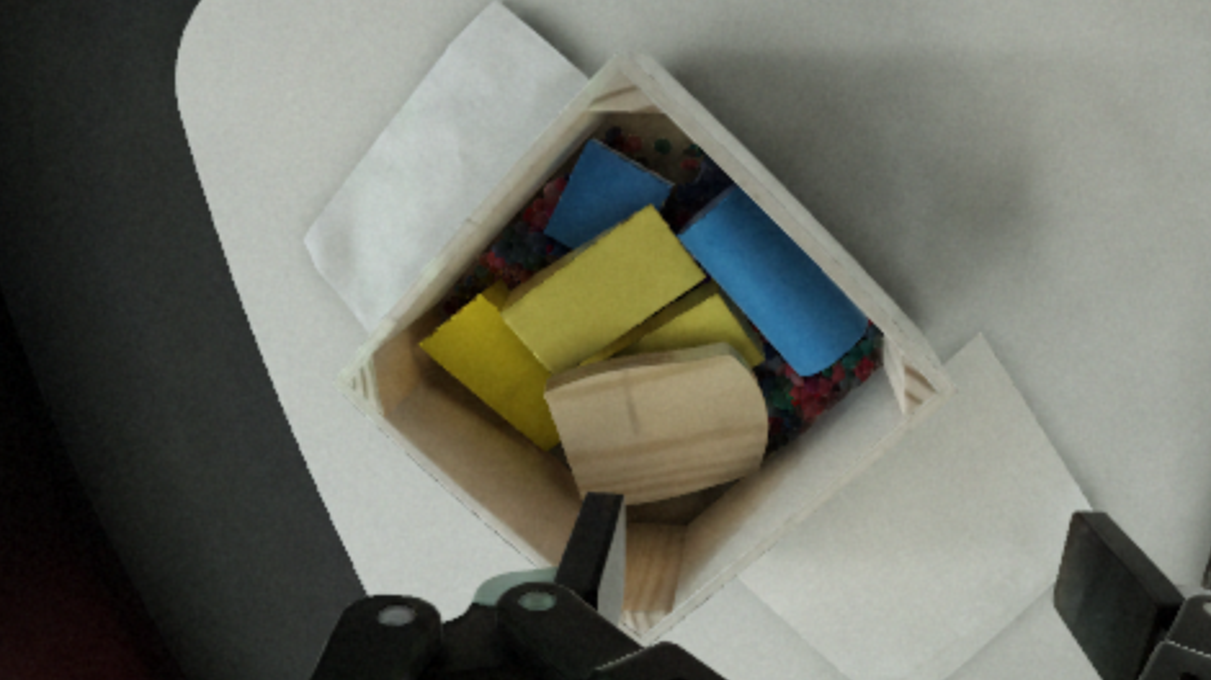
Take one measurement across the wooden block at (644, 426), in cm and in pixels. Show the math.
Real size ≈ 6.8 cm
Opposite edges: (564, 446), (762, 397)
Apparent size = √((762 - 564)² + (446 - 397)²) = 204 px
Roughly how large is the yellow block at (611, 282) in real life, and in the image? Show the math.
Real size ≈ 5.9 cm
Opposite edges: (524, 342), (677, 237)
Apparent size = √((677 - 524)² + (342 - 237)²) = 186 px
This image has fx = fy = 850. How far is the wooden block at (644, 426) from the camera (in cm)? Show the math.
Distance = focal length · real size / apparent size = 850 · 6.8 / 204 = 28.3 cm
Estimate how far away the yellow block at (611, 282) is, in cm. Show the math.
Distance = focal length · real size / apparent size = 850 · 5.9 / 186 = 27.0 cm
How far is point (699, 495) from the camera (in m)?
0.315
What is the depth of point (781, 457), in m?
0.296
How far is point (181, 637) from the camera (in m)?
0.714
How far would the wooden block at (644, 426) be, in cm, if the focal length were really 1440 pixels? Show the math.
Distance = focal length · real size / apparent size = 1440 · 6.8 / 204 = 48.0 cm
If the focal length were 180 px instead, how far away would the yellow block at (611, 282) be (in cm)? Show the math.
Distance = focal length · real size / apparent size = 180 · 5.9 / 186 = 5.7 cm
